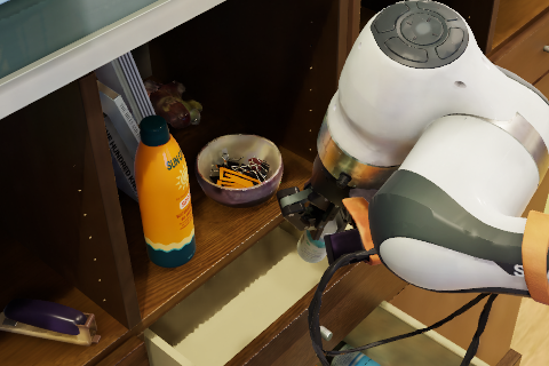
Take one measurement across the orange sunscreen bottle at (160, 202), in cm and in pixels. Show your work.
Real size ~ 5.7 cm
Edge pixels: (139, 205), (190, 198)
Size in the image = sqrt((190 - 139)**2 + (205 - 198)**2) = 51 px
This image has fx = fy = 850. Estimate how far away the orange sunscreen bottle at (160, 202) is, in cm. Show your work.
Depth = focal length * real size / size in the image = 850 * 5.7 / 51 = 95.0 cm
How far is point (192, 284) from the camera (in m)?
0.979
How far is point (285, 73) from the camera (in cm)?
108.5
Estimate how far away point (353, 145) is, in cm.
69.7
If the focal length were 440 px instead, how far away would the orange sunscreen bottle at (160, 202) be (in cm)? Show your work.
Depth = focal length * real size / size in the image = 440 * 5.7 / 51 = 49.2 cm
